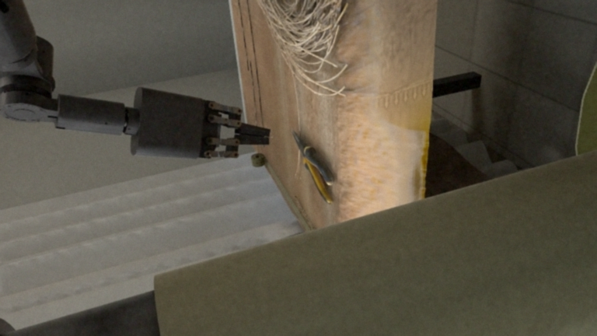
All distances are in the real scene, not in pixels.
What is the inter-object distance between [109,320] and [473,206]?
0.865 feet

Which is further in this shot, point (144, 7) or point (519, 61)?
point (144, 7)

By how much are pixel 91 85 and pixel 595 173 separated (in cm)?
204.8

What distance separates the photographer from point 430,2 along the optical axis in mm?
532

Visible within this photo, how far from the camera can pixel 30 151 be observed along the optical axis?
1640mm

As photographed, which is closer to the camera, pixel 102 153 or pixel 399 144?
pixel 399 144

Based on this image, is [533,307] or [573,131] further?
[573,131]

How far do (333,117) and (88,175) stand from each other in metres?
1.104

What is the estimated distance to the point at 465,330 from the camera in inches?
11.86

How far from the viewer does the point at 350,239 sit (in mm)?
333

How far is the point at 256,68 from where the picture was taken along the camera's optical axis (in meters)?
0.970

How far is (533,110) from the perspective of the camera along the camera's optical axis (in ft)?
4.096

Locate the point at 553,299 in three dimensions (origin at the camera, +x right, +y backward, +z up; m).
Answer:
(0.171, -0.319, -0.088)

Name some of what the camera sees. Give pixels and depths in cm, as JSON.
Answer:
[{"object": "green measuring tape", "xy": [255, 160], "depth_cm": 108.9}]

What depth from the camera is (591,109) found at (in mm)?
669

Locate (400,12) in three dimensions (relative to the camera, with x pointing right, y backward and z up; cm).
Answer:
(11.4, -53.3, 17.3)

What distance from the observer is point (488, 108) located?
1.414 meters

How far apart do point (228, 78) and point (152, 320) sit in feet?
6.238
